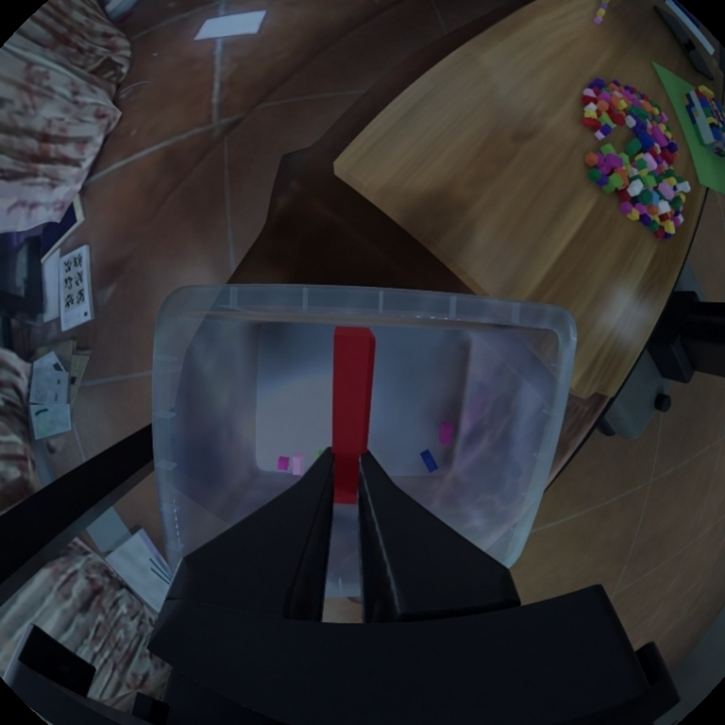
<question>What distance separates the surface at (409, 273) from the long red brick near (359, 396)?
(A) 10.2 centimetres
(B) 29.0 centimetres
(C) 17.2 centimetres</question>
<answer>C</answer>
<question>Which one's nearer, the surface at (446, 223) or the long red brick near (359, 396)?
(A) the surface at (446, 223)
(B) the long red brick near (359, 396)</question>
<answer>B</answer>
<question>Checking: how far is the surface at (347, 137) from my camera right now?
(A) 47.0 centimetres
(B) 22.6 centimetres</question>
<answer>B</answer>
<question>Distance of the surface at (251, 225) from camera < 30 centimetres?
(A) No
(B) Yes</question>
<answer>A</answer>
